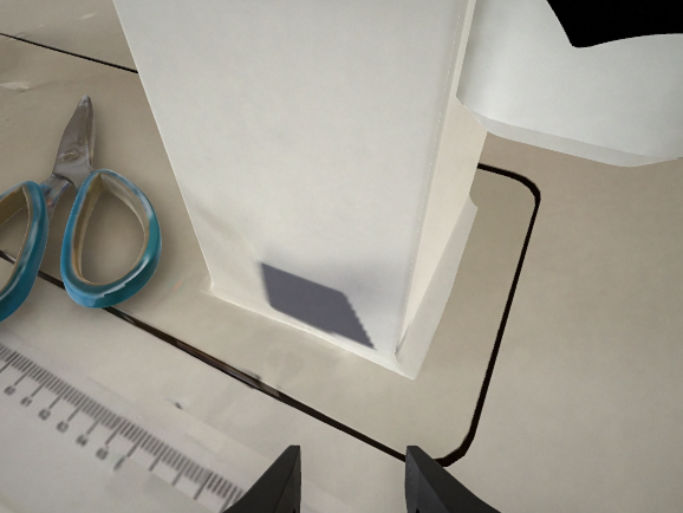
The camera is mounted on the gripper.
Subtracting the depth of the spot at pixel (438,315) from that of the blue handled scissors at pixel (78,170) gives 0.05 metres.
The spot at pixel (351,263) is at a depth of 0.14 metres.
The distance from the camera to the spot at pixel (378,303) is 0.14 metres.
The range from the camera to the spot at pixel (325,357) is 0.18 metres.
The distance from the camera to the spot at pixel (490,130) is 0.10 metres.
Measured in 3D, the distance from the spot at pixel (490,130) to the blue handled scissors at pixel (78,170) is 0.24 metres.
In camera coordinates, the spot at pixel (47,265) has a depth of 0.21 metres.
The z-distance from the camera to the spot at pixel (268,130) is 0.11 metres.
